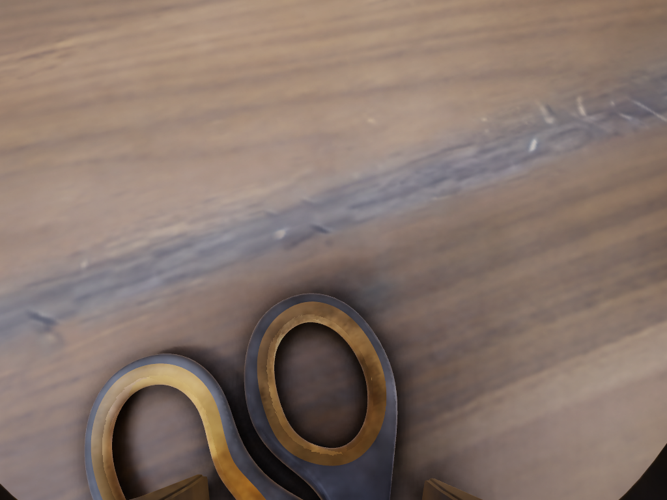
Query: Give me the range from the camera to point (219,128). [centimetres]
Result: 20.0
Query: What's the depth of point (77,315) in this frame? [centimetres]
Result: 17.4
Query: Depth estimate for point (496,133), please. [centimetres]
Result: 20.6
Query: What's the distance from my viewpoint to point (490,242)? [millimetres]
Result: 190
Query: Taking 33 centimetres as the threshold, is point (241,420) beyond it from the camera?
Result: no
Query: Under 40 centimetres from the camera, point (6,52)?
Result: yes
